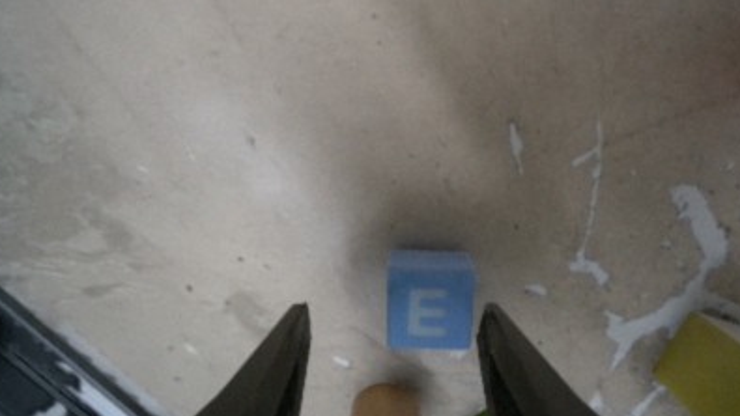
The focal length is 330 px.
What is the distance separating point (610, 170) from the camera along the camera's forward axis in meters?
0.105

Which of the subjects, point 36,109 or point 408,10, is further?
point 36,109

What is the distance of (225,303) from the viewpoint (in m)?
0.135

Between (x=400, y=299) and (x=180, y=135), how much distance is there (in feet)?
0.306

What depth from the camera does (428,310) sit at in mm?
109

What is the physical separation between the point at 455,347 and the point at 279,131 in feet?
0.310

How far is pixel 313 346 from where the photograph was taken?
13.7 centimetres

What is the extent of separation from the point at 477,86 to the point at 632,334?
0.366ft

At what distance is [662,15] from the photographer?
0.090 meters

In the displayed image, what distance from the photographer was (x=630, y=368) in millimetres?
126

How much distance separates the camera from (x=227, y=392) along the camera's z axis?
0.067 metres

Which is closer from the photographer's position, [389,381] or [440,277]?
[440,277]

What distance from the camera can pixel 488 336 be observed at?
0.090 m

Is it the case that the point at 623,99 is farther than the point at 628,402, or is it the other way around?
the point at 628,402

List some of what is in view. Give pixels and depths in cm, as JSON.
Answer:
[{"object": "blue letter block", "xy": [443, 306], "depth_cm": 10.8}]

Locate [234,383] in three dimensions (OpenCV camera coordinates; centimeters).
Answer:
(-2.7, 3.5, 6.9)

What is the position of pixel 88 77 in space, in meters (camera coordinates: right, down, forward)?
(-0.093, -0.044, 0.113)

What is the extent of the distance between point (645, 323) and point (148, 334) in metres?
0.195
